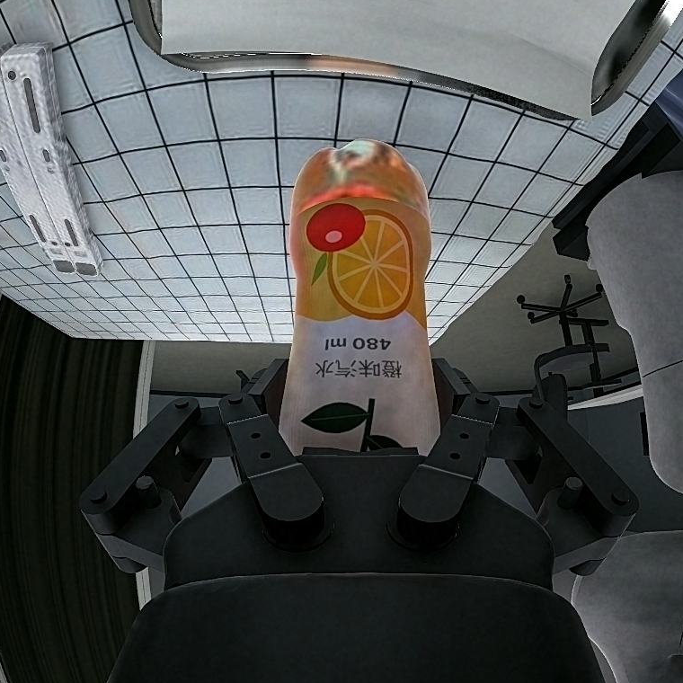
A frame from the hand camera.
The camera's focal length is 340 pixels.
the white folded laptop stand seen at (36, 106) distance to camera: 109 millimeters
the white folded laptop stand seen at (36, 106) distance from the surface at (678, 353): 440 millimeters
camera-nearest of the surface at (220, 32) and the surface at (475, 453): the surface at (475, 453)
